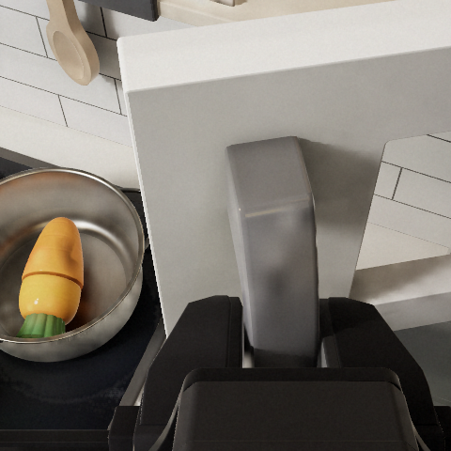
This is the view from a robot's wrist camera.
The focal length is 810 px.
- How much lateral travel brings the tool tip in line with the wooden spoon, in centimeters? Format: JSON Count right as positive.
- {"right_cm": -11.9}
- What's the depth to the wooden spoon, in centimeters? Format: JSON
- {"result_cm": 49.1}
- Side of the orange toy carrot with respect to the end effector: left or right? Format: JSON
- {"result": "left"}
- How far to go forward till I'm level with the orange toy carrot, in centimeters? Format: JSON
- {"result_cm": 27.1}
